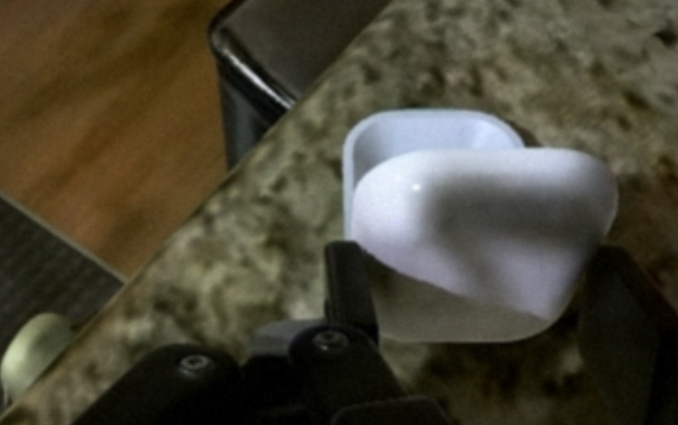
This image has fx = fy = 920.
**Question:** Depth to point (x=481, y=361), please.
A. 31 inches
B. 20 inches
C. 13 inches
D. 8 inches
**Answer:** D. 8 inches

**Question:** Work out which of the small white container at (x=477, y=229) and point (x=266, y=38) is closer to the camera.
A. the small white container at (x=477, y=229)
B. point (x=266, y=38)
**Answer:** A. the small white container at (x=477, y=229)

**Question:** The small white container at (x=477, y=229) from point (x=24, y=285), distance?
A. 25 inches
B. 49 inches
**Answer:** B. 49 inches

**Question:** What's the distance from my viewpoint to point (x=169, y=17)?
A. 62 inches
B. 30 inches
**Answer:** A. 62 inches

**Question:** camera distance: point (x=413, y=339) less than point (x=109, y=158)?
A. No
B. Yes
**Answer:** B. Yes

**Question:** Say which is more distant from the camera: point (x=24, y=285) or point (x=384, y=158).
A. point (x=24, y=285)
B. point (x=384, y=158)
**Answer:** A. point (x=24, y=285)

**Question:** how far between point (x=481, y=361) and point (x=169, y=17)
A. 124 inches
B. 57 inches
**Answer:** B. 57 inches

